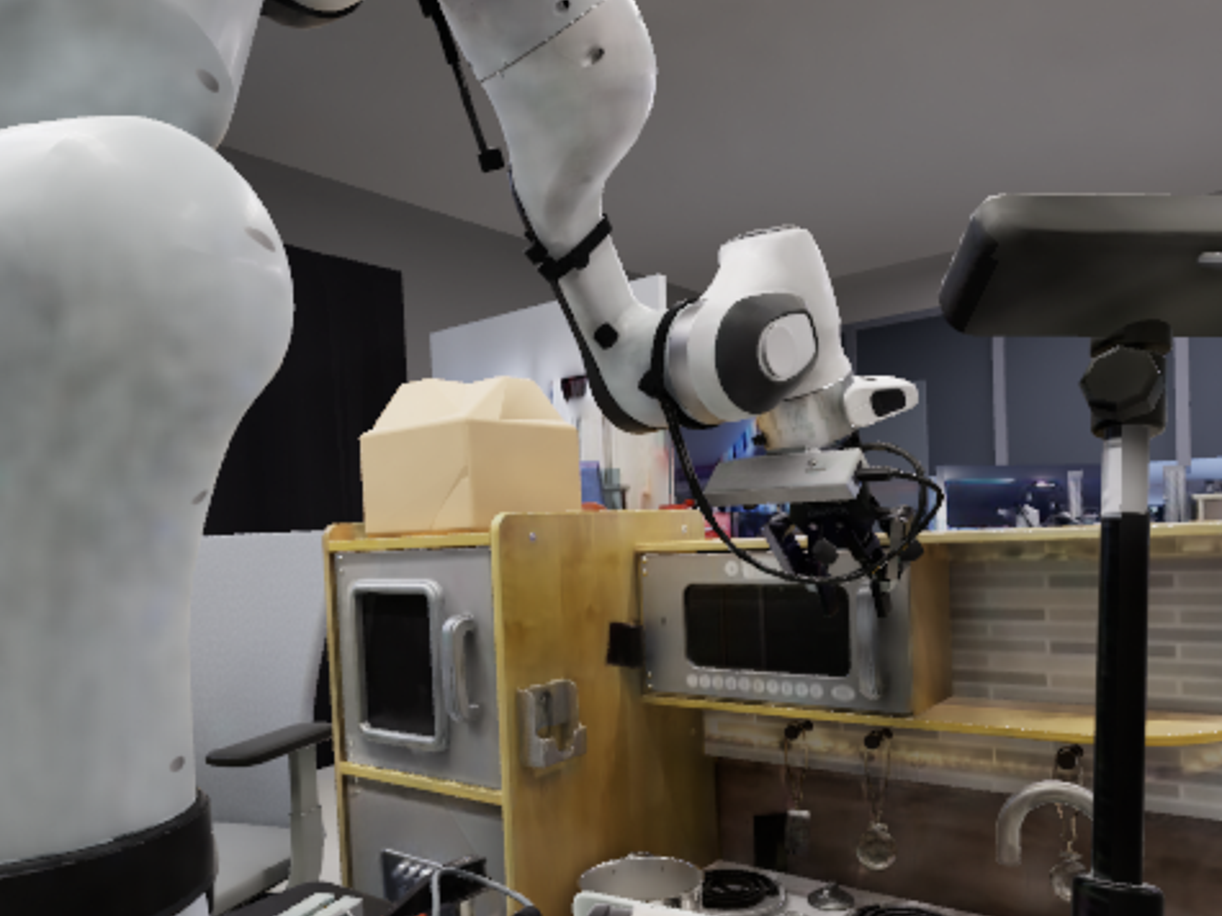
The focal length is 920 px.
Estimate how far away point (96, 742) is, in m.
0.326
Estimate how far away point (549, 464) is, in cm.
102.0
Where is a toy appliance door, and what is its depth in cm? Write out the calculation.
Pixel: (430, 613)
Endpoints: (412, 550), (423, 776)
Size in pixels = sqrt((423 - 412)^2 + (776 - 550)^2) = 226 px
Actual size ≈ 24.2 cm
Distance = focal length * actual size / size in pixels = 920 * 24.2 / 226 = 98.5 cm
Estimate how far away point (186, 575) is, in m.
0.359
